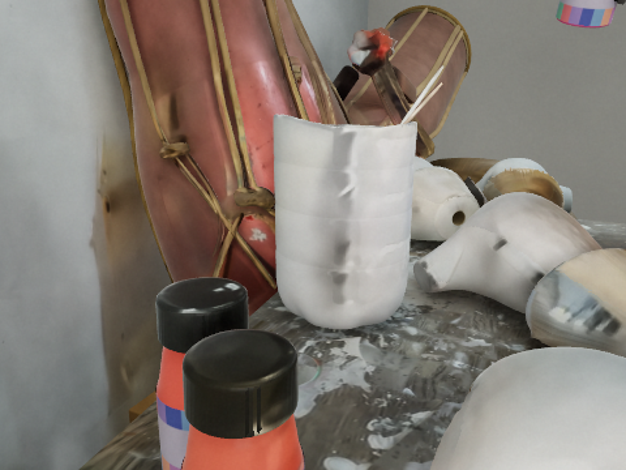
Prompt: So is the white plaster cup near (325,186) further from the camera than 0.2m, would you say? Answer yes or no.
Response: yes

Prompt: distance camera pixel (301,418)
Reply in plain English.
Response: 0.257m from the camera.

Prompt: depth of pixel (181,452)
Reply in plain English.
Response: I'd say 0.203m.

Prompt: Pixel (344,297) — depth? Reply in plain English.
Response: Roughly 0.330m.

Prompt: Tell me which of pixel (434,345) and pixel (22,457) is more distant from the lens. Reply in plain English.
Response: It would be pixel (22,457).

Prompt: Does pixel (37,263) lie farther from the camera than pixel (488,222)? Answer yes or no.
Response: yes

